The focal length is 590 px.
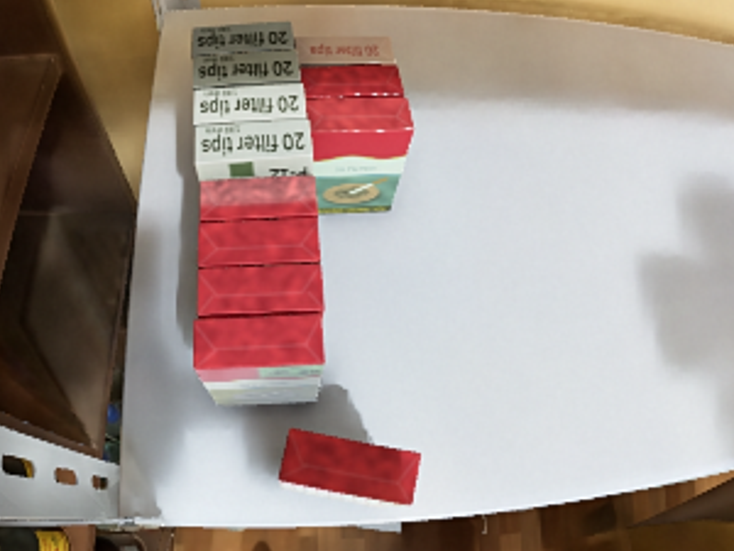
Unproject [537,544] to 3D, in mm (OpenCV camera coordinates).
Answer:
(381, 572, 1150)

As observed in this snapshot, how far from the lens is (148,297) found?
335mm

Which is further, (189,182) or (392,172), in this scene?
(189,182)

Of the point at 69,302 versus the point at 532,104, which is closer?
the point at 532,104

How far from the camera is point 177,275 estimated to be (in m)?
0.343

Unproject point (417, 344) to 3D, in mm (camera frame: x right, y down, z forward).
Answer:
(30, 40, 345)

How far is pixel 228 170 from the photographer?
0.269m

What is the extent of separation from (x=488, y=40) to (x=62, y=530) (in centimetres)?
65.0

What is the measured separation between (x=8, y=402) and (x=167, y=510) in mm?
451

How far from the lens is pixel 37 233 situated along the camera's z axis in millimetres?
698

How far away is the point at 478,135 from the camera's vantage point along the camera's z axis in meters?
0.410

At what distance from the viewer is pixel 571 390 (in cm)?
34.5

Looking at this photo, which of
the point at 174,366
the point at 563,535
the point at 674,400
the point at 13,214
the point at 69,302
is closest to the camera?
the point at 174,366

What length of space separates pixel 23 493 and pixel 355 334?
20.8cm

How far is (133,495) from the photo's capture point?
0.950 feet

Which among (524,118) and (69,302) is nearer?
(524,118)

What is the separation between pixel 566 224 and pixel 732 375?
0.165 meters

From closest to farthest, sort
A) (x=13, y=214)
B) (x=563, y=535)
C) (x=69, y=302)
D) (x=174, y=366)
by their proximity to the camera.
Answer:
(x=174, y=366) < (x=13, y=214) < (x=69, y=302) < (x=563, y=535)

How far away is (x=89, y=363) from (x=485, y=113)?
1.713 feet

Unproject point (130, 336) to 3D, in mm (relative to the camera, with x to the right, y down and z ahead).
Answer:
(-137, 37, 324)

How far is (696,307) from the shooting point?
1.244ft

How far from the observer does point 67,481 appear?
0.581 metres

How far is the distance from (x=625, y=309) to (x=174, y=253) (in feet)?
0.966
